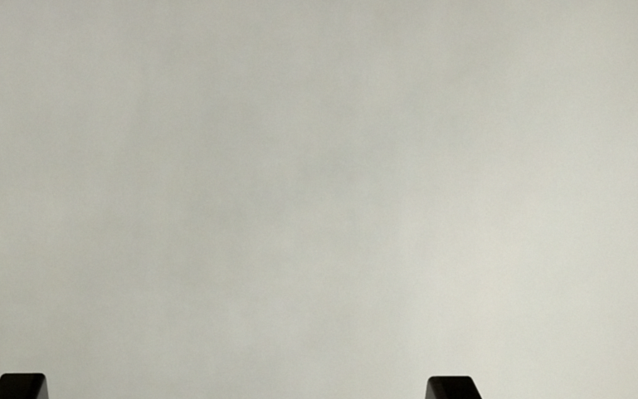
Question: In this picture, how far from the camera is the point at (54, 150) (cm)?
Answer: It's 59.4 cm away.

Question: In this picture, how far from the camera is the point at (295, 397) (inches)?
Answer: Estimated at 24.0 in.

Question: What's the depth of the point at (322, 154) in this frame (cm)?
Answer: Depth: 56.6 cm.

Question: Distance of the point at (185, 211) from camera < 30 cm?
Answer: nope

